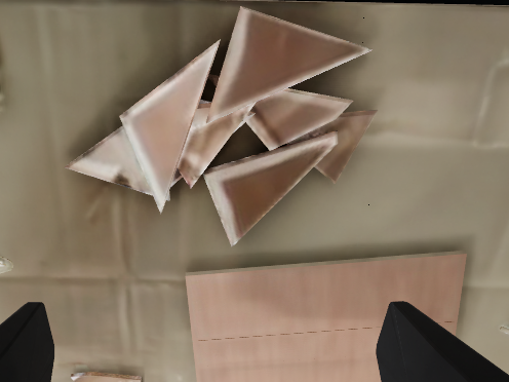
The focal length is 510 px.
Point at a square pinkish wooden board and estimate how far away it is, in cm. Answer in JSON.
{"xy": [241, 309], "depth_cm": 23.1}
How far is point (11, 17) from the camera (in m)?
0.177
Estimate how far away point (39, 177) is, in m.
0.206
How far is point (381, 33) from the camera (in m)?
0.177
